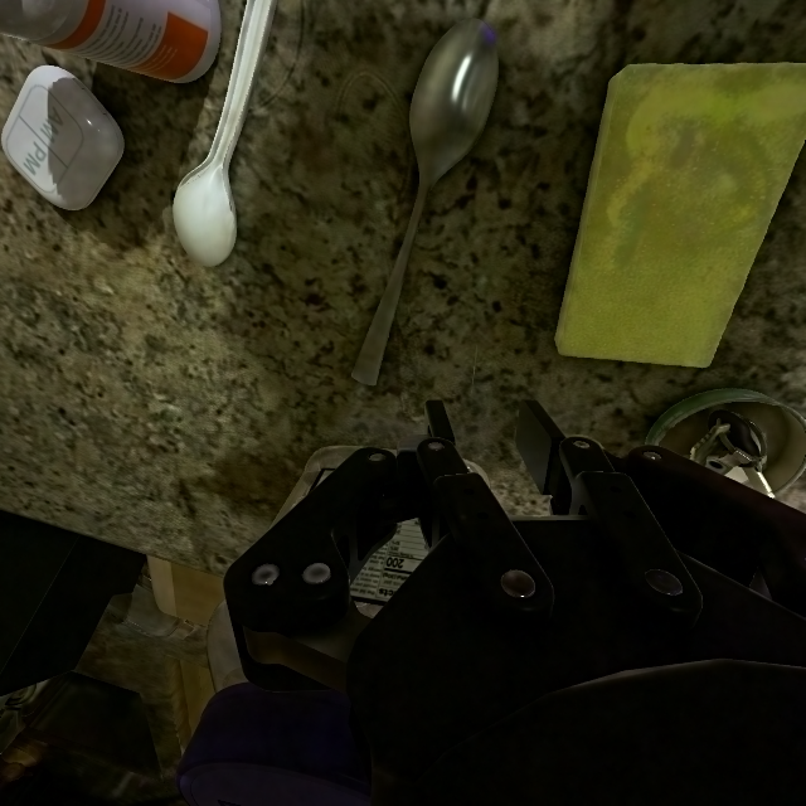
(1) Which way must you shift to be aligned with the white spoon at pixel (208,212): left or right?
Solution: Left.
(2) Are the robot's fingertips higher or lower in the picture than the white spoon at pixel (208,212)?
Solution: Lower.
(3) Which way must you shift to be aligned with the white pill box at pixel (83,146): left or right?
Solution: Left.
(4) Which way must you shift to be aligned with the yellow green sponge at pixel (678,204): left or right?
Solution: Right.
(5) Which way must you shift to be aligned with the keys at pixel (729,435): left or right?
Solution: Right.
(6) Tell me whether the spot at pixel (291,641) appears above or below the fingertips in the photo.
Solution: Below.
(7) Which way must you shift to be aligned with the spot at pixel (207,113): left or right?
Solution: Left.
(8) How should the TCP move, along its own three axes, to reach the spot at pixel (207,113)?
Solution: Left 12.5 cm, then up 12.6 cm, then forward 8.5 cm.
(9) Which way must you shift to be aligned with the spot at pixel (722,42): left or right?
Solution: Right.
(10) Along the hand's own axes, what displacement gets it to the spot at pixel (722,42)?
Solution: Right 9.0 cm, then up 14.0 cm, then forward 4.0 cm.
